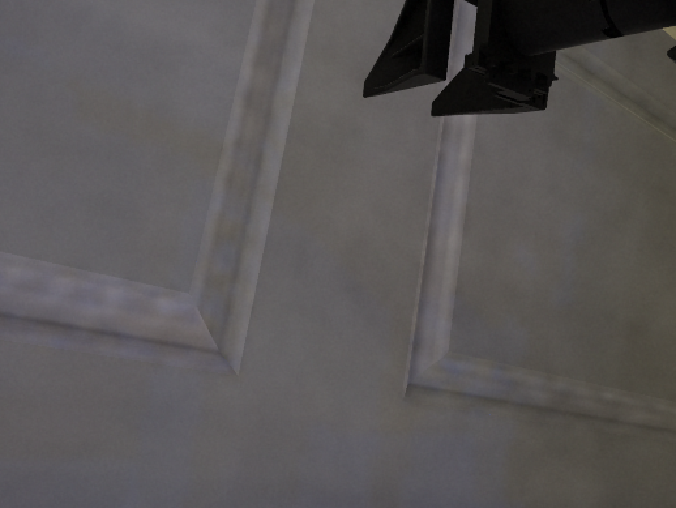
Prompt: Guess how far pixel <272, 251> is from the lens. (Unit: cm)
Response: 44.1 centimetres

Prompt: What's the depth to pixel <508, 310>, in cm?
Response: 61.3 centimetres

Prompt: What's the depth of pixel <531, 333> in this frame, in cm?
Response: 63.5 centimetres

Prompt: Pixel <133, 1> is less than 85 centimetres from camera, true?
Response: yes

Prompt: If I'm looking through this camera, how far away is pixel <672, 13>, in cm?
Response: 26.4 centimetres

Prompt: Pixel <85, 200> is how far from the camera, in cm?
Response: 35.6 centimetres

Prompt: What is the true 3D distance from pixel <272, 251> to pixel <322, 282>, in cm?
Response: 5.9 centimetres

